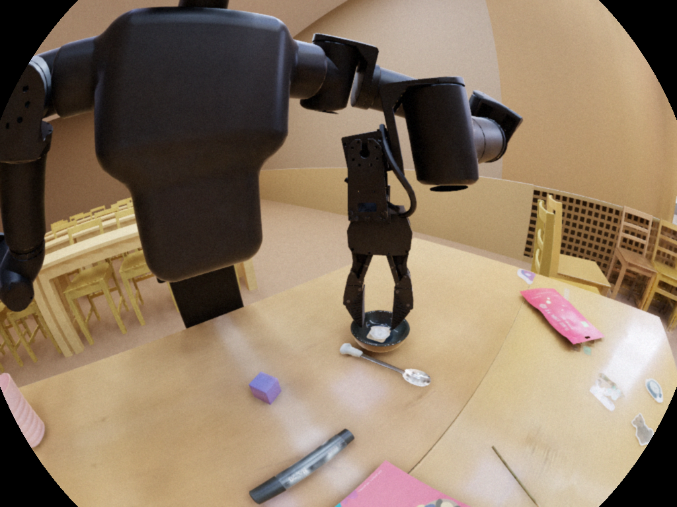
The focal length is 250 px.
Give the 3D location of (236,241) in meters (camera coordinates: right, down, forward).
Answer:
(-0.136, -0.015, 0.316)

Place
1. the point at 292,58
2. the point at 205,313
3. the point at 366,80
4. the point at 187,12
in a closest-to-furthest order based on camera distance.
the point at 187,12 → the point at 292,58 → the point at 366,80 → the point at 205,313

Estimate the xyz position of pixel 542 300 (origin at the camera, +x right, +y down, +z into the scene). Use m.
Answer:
(0.447, 0.102, 0.416)

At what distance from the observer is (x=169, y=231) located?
0.250 m

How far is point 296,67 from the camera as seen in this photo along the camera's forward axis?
0.909 ft

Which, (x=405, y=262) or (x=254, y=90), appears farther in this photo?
(x=405, y=262)

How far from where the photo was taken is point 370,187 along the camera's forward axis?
250mm

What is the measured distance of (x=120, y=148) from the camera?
16.8 centimetres

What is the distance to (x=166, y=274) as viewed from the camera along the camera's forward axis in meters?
0.265

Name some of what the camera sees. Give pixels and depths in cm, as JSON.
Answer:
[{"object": "black marker", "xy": [308, 467], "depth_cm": 18.5}, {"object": "purple cube", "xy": [268, 393], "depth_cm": 27.3}, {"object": "silver long spoon", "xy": [346, 348], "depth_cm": 37.2}, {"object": "pink packet", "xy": [557, 311], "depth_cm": 36.8}]

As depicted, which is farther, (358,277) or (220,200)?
(358,277)

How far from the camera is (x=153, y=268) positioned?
25.8 cm

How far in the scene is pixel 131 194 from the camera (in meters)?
0.220

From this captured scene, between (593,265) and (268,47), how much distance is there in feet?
6.575

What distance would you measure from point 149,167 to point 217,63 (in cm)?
13.6

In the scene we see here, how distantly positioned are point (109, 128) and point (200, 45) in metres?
0.129

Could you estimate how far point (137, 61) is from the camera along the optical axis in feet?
0.455

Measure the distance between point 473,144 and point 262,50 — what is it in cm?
26.7
